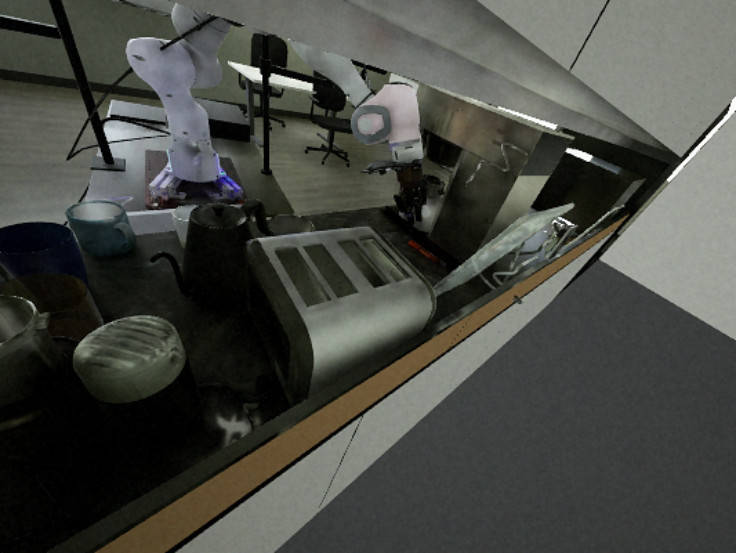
What depth would a depth sensor at the camera report for the small whiteboard at x=449, y=277, in millimetres?
=> 557 millimeters
Could you figure out which of the dark grey pitcher at x=211, y=274 and the spot at x=156, y=161 is farther away?
=> the spot at x=156, y=161
Depth to the spot at x=134, y=184, please. I need it in millimetres.
=> 1058 millimeters
Is the distance from the camera to the dark blue cup at x=40, y=253 smaller than the distance from the camera to the spot at x=430, y=199?
=> yes
